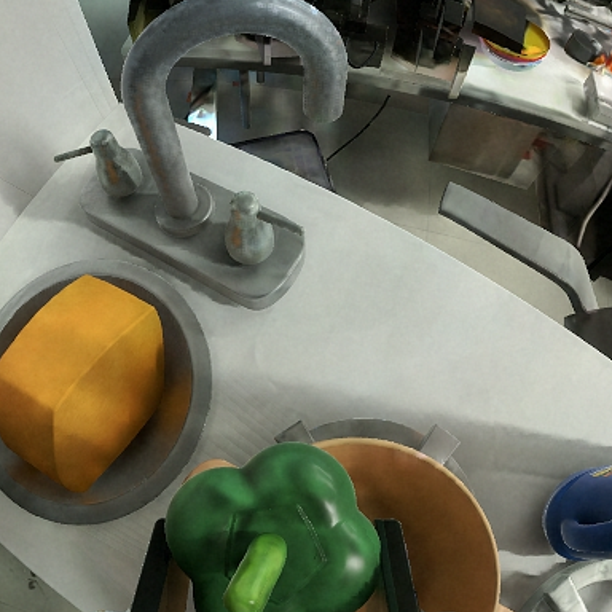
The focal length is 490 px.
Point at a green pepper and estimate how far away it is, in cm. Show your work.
Location: (290, 533)
Opposite edges: (191, 581), (361, 511)
Apparent size = sqrt((361 - 191)^2 + (581 - 511)^2) = 184 px
Real size ≈ 4.1 cm
Distance from the camera = focal length * real size / apparent size = 490 * 4.1 / 184 = 10.9 cm
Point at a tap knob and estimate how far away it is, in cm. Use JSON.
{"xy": [246, 235], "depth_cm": 24.7}
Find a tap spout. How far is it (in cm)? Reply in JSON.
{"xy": [330, 64], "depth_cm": 17.7}
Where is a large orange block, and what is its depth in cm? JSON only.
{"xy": [48, 376], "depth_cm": 22.6}
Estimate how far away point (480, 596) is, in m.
0.182
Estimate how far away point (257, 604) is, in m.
0.080
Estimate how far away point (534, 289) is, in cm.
126.3
